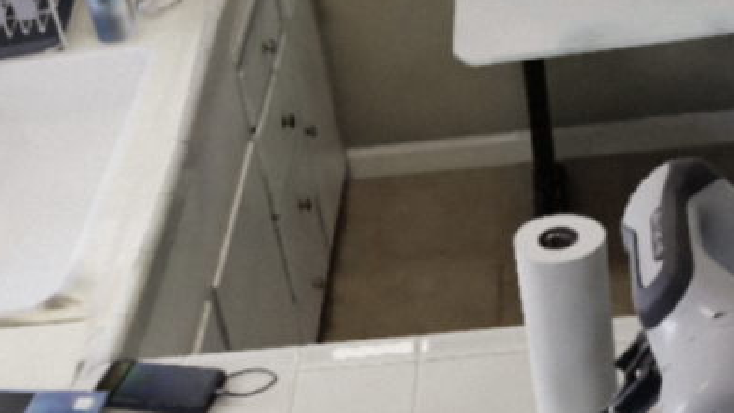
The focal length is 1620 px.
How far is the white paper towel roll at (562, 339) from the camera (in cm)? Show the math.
Actual size ≈ 9.0 cm
Edge pixels: (528, 343), (613, 335)
Apparent size = sqrt((613 - 528)^2 + (343 - 335)^2) = 85 px
Distance from the camera = focal length * actual size / apparent size = 1620 * 9.0 / 85 = 171.5 cm
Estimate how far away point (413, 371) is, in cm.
200.0
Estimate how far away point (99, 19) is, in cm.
284.3
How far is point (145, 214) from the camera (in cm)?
240.3
